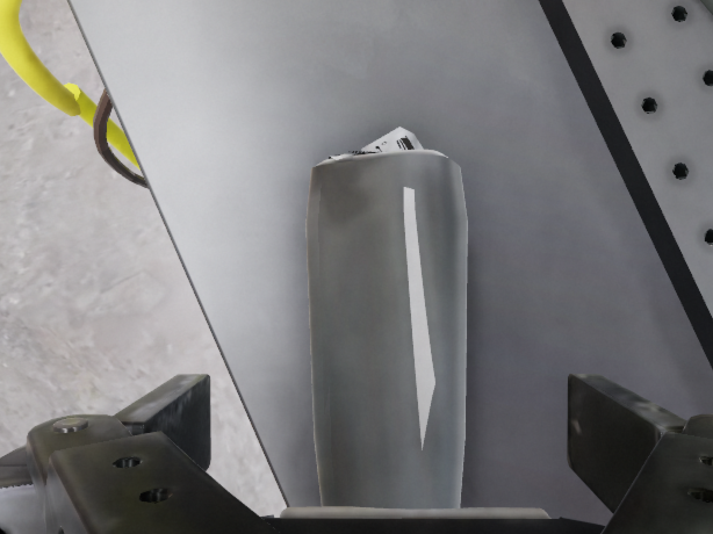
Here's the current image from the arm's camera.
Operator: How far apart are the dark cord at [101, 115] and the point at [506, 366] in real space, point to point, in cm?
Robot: About 20.6 cm.
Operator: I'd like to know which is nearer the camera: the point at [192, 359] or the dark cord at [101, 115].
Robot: The dark cord at [101, 115], it seems.
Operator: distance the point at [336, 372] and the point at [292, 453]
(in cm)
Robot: Straight line: 4.9 cm.
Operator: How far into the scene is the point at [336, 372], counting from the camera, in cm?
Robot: That's 15.3 cm.
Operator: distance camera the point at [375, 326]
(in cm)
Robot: 14.8 cm, roughly.
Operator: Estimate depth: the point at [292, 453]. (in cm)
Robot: 18.5 cm, roughly.
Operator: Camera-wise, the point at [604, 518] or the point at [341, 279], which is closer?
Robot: That would be the point at [341, 279].
